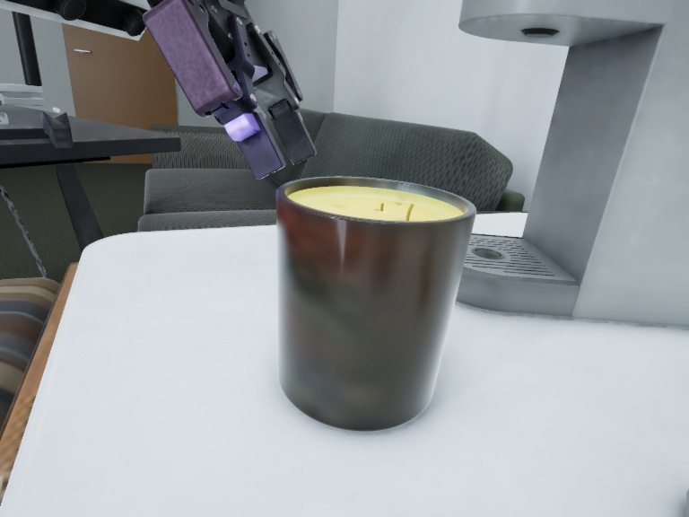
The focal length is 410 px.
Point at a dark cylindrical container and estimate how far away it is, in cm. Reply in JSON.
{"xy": [378, 304], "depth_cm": 15.8}
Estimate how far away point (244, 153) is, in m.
0.263
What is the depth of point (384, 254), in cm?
15.0
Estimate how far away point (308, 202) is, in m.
0.199
